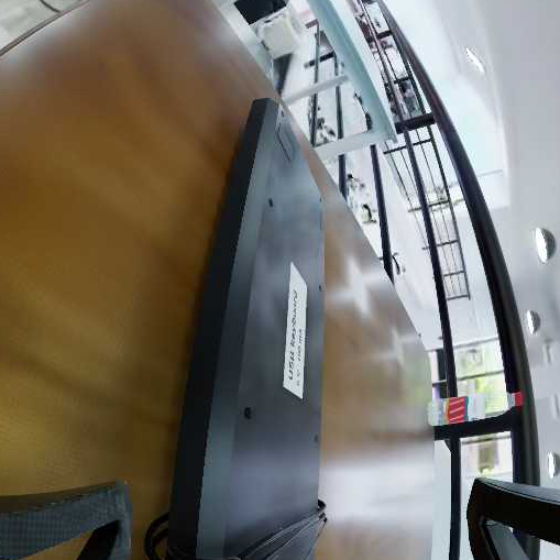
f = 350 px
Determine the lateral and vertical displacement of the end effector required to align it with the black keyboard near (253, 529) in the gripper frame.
left 1.8 centimeters and down 4.1 centimeters

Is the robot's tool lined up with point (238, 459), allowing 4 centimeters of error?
yes

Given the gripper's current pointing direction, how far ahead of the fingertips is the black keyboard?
4.2 centimeters

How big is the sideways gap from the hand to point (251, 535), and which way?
left 1.8 centimeters

